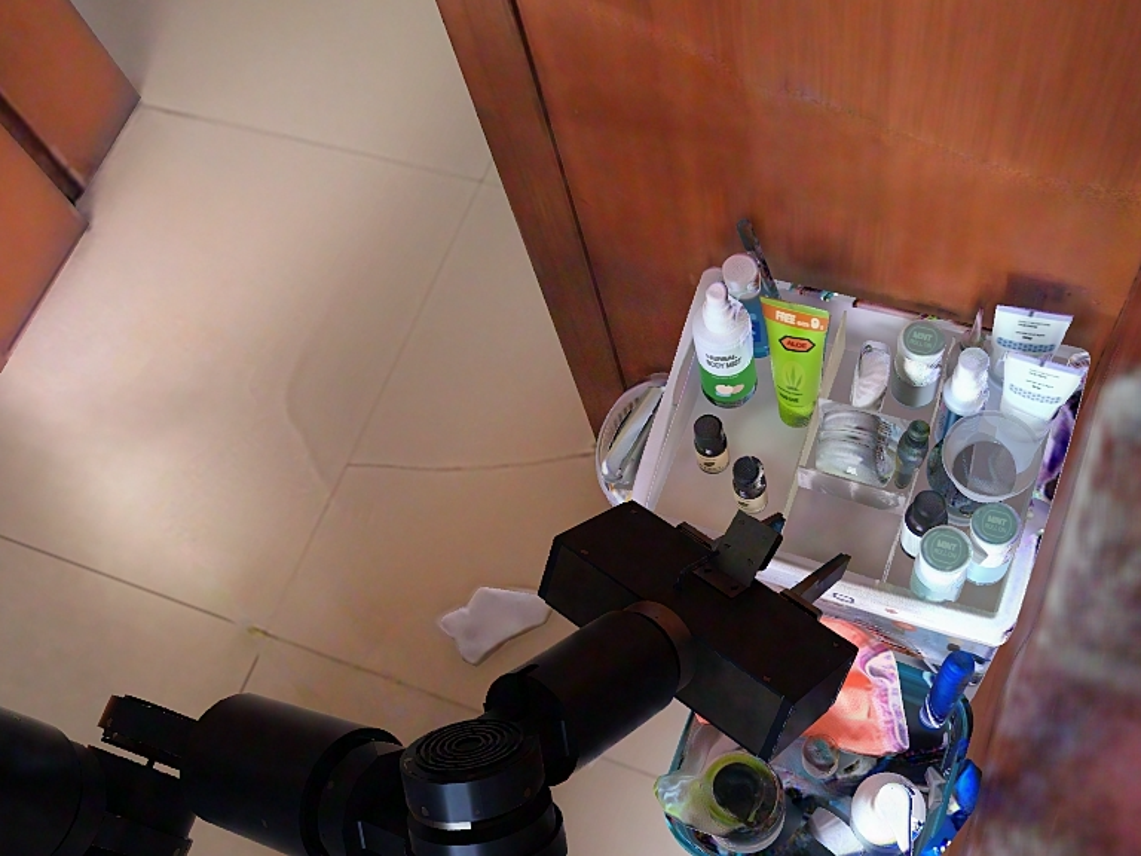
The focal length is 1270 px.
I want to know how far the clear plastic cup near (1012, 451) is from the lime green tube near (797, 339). Around 6.0 inches
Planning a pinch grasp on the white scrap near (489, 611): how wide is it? Around 3.5 inches
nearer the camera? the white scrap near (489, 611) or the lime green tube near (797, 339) The lime green tube
